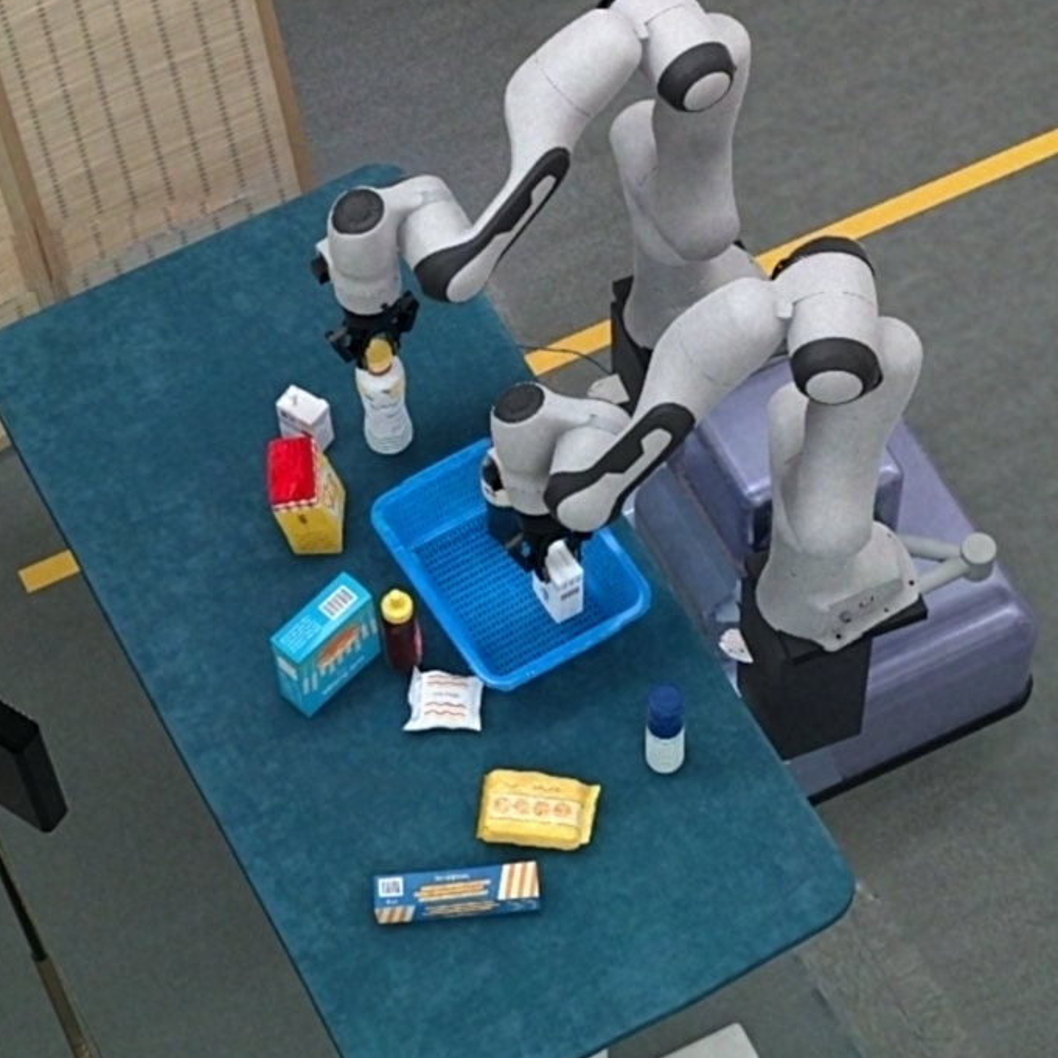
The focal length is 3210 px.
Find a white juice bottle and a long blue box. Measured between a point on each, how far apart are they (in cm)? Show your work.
White juice bottle: pixel (384, 393), depth ~ 441.5 cm
Long blue box: pixel (390, 904), depth ~ 421.9 cm
Offset in the image plane ~ 67.8 cm
Depth offset = 441.5 - 421.9 = 19.6 cm
Straight-line distance = sqrt(offset in the image plane**2 + depth offset**2) = sqrt(67.8**2 + 19.6**2) = 70.6 cm
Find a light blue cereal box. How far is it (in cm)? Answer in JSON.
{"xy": [306, 681], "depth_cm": 433.1}
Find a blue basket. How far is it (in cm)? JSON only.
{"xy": [398, 536], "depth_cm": 450.3}
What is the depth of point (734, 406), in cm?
459.6
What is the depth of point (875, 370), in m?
3.83
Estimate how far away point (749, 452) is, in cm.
455.6
